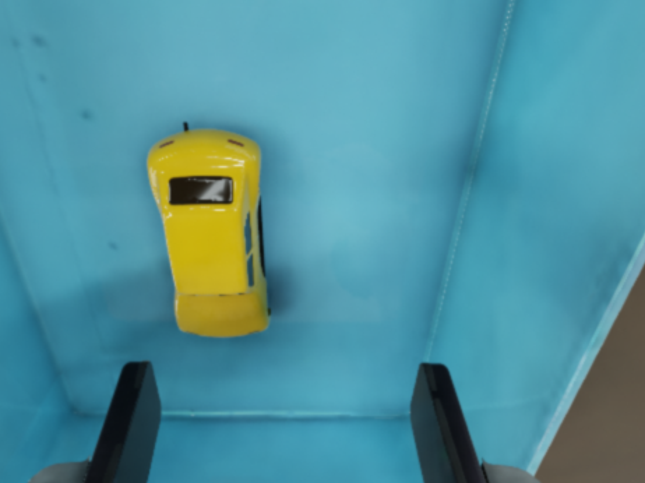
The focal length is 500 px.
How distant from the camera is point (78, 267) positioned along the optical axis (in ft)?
0.795

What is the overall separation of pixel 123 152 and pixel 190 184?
42 mm

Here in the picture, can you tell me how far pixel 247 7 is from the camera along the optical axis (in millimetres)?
187

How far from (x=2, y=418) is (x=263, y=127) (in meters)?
0.189

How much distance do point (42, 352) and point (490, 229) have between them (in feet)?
0.792

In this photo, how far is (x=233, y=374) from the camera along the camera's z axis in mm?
290

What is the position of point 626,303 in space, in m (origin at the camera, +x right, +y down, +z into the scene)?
(0.162, 0.036, 0.283)

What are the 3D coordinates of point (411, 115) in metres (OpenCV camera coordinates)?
(0.035, -0.051, 0.213)

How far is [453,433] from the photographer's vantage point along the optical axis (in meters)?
0.105

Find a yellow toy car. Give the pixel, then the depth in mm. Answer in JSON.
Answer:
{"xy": [204, 217], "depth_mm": 195}

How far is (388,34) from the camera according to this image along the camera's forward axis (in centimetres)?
19.6

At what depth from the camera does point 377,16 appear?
0.192 meters

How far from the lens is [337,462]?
0.947 ft

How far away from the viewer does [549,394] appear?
17.2 cm
